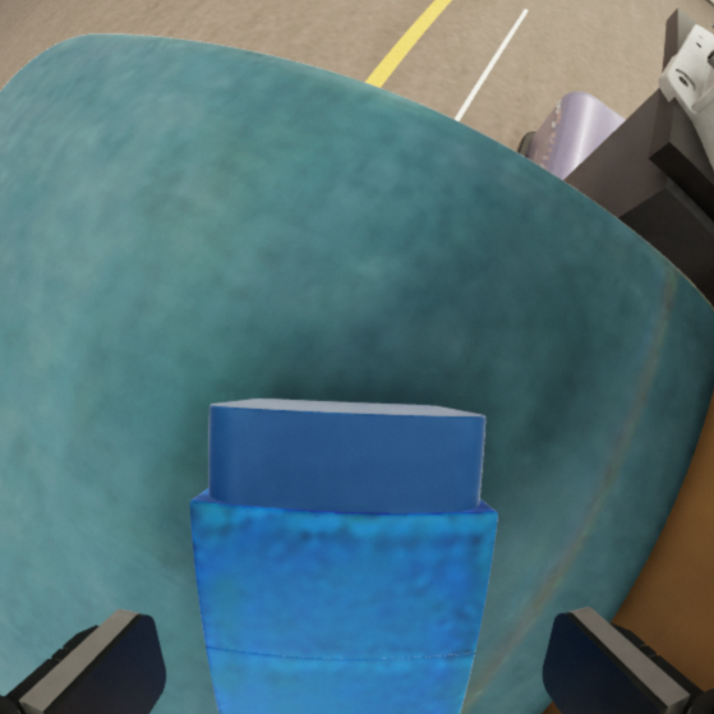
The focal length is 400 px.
Tell me which of the blue rectangular block @ <331, 626> and pixel <677, 327> is more distant from the lens.
Pixel <677, 327>
Depth estimate for pixel <567, 604>, please.
132 mm
For my depth test, please say which of pixel <309, 254> and pixel <242, 608> is the farther object.
Pixel <309, 254>
